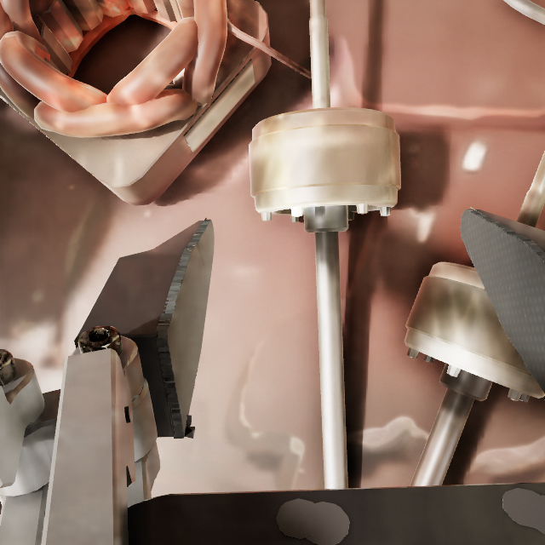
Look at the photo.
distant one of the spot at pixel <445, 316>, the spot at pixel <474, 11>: the spot at pixel <474, 11>
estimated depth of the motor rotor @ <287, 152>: 15.3 cm
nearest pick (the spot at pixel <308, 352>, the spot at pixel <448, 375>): the spot at pixel <448, 375>
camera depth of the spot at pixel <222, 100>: 17.5 cm
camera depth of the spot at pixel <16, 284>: 19.5 cm
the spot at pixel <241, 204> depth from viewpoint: 19.6 cm
